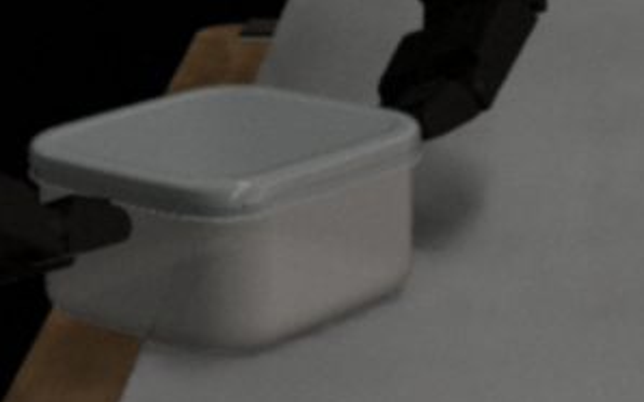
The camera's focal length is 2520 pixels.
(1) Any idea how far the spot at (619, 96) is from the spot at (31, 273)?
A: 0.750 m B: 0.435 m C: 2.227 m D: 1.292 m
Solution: B
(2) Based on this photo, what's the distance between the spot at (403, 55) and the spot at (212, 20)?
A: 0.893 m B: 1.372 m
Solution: B
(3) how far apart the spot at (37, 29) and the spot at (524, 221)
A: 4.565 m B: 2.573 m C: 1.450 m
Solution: C
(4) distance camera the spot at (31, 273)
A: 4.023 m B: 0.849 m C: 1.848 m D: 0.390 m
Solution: B
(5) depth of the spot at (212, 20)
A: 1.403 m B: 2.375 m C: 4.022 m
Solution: B
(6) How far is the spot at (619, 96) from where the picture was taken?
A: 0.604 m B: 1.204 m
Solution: B
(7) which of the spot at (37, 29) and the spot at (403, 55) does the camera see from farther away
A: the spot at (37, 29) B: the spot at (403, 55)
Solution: A
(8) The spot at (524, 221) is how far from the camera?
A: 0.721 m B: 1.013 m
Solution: B
